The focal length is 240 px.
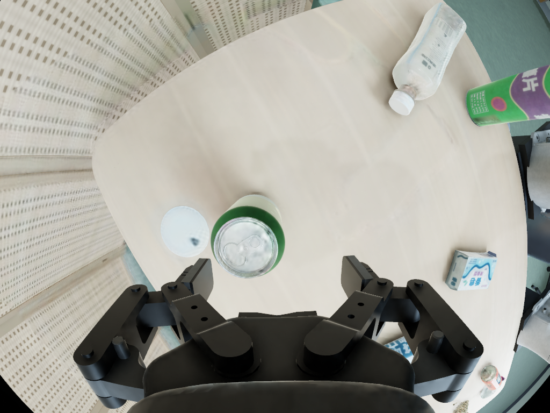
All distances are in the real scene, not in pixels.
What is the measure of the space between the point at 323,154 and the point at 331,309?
0.221 m

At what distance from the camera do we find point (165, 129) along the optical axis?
0.279 meters

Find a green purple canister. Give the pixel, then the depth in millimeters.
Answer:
(508, 104), 186 millimeters

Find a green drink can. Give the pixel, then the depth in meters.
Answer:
[253,251], 0.190 meters

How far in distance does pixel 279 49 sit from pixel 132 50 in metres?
0.389

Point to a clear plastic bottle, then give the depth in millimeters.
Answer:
(437, 30), 204 millimeters

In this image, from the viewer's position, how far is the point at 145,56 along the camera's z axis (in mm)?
448

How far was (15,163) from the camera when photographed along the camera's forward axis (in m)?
0.226

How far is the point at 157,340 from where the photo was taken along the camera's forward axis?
107.9 centimetres

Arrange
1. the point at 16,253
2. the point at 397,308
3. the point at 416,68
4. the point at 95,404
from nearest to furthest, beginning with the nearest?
1. the point at 397,308
2. the point at 416,68
3. the point at 16,253
4. the point at 95,404

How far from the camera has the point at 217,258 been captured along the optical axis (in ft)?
0.616

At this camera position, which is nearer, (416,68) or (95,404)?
(416,68)

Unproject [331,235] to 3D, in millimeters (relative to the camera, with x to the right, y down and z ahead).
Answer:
(74, 38, 303)

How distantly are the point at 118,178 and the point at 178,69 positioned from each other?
52.9 cm

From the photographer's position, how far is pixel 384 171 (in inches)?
11.45

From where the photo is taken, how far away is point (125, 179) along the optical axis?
288mm

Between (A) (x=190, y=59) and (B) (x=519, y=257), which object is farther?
(A) (x=190, y=59)

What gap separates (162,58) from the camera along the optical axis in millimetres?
517

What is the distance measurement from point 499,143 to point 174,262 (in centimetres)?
58.7

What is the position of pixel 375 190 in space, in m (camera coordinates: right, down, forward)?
(0.133, -0.022, 0.295)

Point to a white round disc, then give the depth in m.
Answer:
[186, 240], 0.299 m
